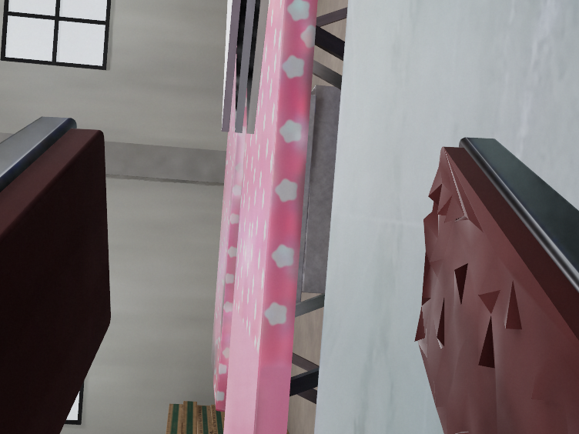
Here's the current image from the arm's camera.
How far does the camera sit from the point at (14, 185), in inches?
2.2in
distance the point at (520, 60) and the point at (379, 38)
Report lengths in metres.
0.412m
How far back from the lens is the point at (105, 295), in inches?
3.0in
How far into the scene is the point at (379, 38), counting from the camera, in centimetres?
87.9cm
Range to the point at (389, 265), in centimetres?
76.4cm
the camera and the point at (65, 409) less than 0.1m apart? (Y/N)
Y
